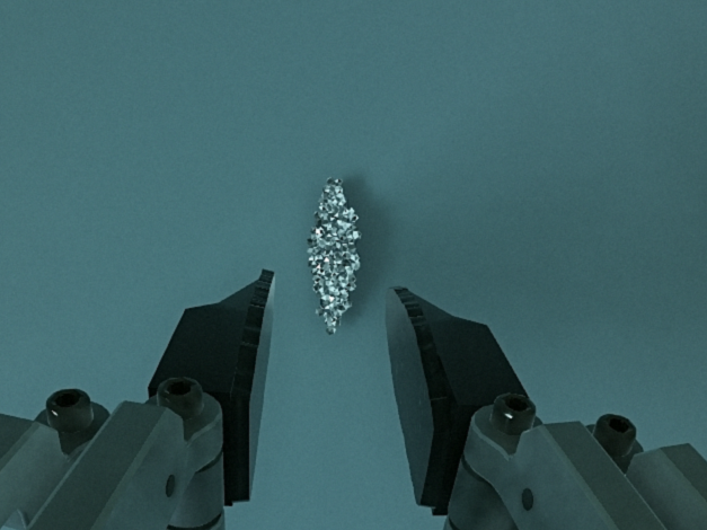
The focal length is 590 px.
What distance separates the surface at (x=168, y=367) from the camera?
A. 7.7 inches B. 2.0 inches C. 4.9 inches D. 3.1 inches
D
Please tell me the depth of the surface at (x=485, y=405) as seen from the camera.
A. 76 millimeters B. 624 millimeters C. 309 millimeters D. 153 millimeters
A
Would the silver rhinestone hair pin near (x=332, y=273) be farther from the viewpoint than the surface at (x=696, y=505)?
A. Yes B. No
A
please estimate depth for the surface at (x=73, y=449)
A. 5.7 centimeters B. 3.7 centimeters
A
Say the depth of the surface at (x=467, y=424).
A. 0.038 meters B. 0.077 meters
B
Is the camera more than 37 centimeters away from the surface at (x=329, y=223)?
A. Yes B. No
B
